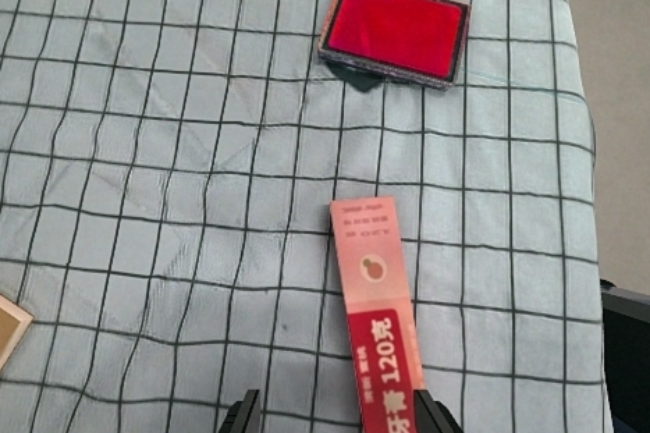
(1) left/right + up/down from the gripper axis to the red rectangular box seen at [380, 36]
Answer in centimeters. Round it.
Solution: Move the gripper 5cm right and 27cm up.
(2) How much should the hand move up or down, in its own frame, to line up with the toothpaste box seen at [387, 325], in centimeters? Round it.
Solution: Go 3cm up.
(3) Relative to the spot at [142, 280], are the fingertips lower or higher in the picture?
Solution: In the picture, the fingertips appear lower than the spot at [142, 280].
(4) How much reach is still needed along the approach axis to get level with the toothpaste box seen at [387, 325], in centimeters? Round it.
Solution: 3cm along the approach axis.
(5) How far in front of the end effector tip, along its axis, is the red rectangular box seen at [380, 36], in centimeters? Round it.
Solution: 5cm along the approach axis.
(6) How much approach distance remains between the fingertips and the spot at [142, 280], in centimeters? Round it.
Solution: Still 7cm.
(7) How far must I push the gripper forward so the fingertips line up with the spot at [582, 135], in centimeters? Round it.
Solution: Estimated 6cm.
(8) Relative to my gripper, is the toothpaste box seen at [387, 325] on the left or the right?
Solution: Right, as far as I can tell.
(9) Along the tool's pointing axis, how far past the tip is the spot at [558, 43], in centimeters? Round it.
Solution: That'd be 5cm.
